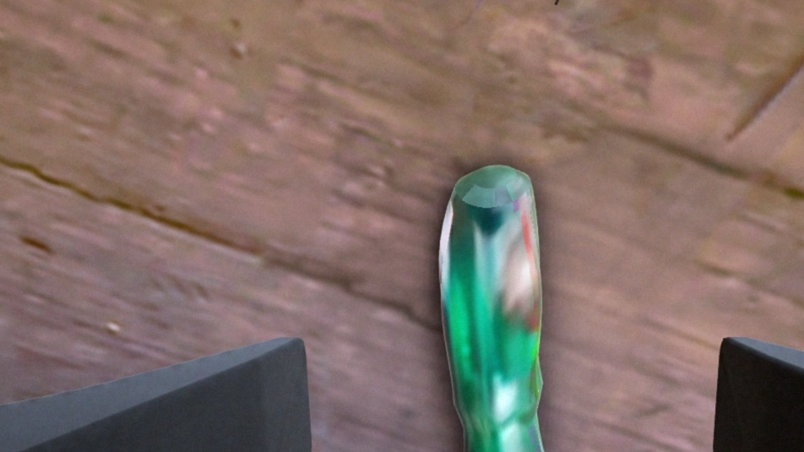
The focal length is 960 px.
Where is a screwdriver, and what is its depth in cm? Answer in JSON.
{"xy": [500, 198], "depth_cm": 17.7}
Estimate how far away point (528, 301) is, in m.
0.182
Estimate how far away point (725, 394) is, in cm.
9.0
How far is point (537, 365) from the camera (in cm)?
19.3
